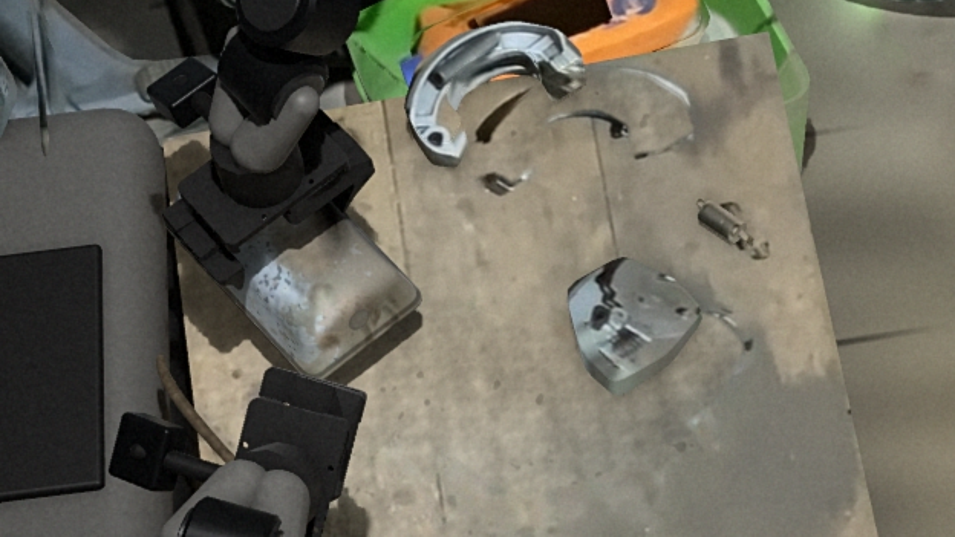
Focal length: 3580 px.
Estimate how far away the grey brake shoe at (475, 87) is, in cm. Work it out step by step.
Actual span ≈ 13.2 cm
Opposite edges: (411, 129), (561, 32)
Span in the image = √((561 - 411)² + (129 - 32)²) = 179 px
Depth = focal length × actual span / span in the image = 3580 × 13.2 / 179 = 264.0 cm
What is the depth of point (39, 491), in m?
2.534
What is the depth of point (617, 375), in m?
2.498
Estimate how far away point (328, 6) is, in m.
2.303
